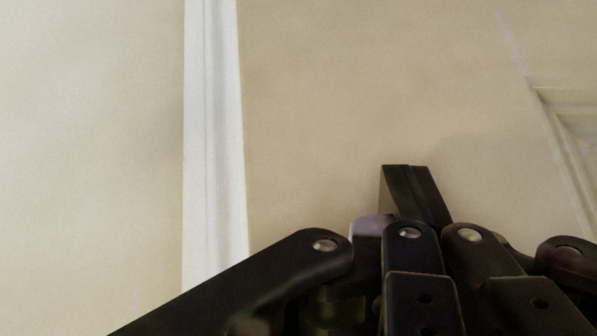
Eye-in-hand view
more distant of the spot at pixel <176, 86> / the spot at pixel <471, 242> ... spot at pixel <176, 86>
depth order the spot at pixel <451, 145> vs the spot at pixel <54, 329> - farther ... spot at pixel <54, 329>
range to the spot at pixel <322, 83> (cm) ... 20
